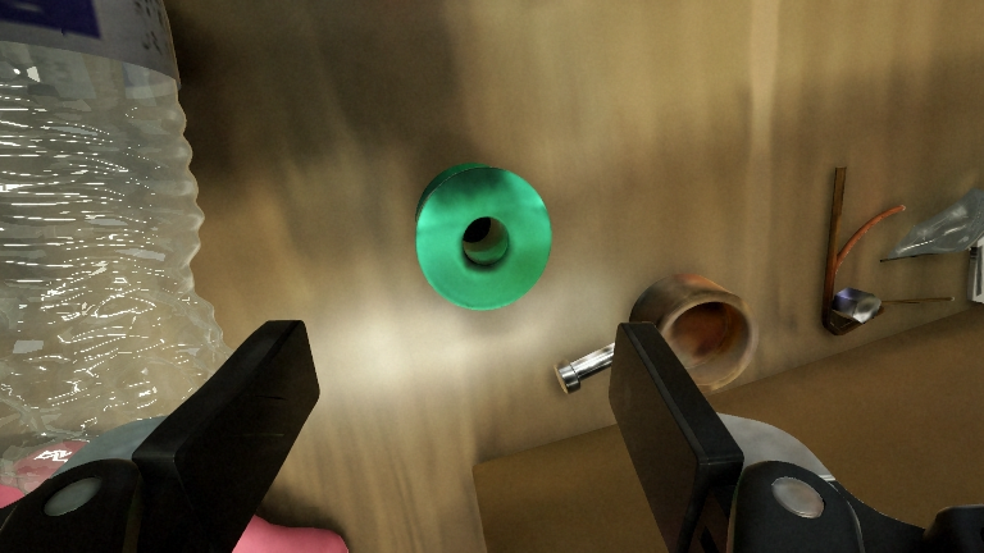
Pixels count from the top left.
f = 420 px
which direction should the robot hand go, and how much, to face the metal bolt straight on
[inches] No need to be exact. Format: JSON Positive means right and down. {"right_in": 2, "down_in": 3}
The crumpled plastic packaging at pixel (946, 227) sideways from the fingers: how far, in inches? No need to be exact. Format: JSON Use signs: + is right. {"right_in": 9}
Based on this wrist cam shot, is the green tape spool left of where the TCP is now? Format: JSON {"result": false}
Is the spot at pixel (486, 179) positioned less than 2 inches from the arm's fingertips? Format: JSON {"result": false}
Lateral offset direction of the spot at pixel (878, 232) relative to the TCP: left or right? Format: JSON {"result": "right"}
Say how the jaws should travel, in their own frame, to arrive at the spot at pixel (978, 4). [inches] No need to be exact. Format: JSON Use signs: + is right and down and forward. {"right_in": 9, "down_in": -3, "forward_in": 6}
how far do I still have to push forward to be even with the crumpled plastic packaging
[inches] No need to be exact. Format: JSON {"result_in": 5}
